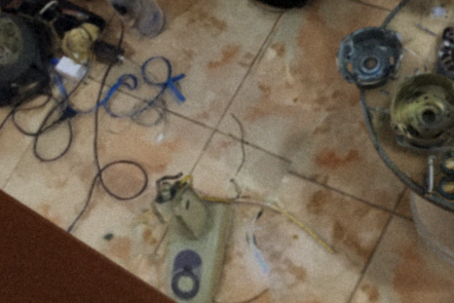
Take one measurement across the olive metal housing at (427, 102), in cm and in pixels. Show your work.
Physical size ≈ 9.3 cm
Endpoints: (427, 72), (427, 144)
Size in the image = 144 - 72 = 72 px
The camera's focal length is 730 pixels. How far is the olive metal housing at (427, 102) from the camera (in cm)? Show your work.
Distance = focal length · physical size / size in the image = 730 · 9.3 / 72 = 94.3 cm
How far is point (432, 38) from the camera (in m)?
1.008
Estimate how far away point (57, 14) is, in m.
1.831
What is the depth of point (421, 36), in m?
1.014
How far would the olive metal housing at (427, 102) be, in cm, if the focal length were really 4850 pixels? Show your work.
Distance = focal length · physical size / size in the image = 4850 · 9.3 / 72 = 626.5 cm
